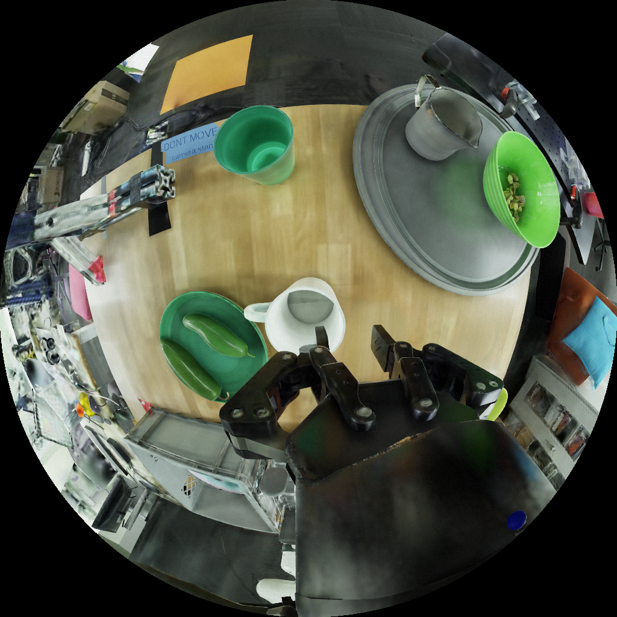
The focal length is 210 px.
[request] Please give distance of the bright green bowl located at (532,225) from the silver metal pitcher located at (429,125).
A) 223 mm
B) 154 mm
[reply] A)
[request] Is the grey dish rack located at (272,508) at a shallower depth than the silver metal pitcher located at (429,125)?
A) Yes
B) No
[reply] B)
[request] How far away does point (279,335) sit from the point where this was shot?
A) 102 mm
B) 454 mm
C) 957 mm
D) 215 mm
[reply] D)
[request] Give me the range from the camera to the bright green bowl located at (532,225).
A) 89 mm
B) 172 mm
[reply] B)
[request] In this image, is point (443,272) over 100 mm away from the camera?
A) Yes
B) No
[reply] A)
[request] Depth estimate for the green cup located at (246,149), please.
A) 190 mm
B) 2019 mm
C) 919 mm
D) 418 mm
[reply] A)
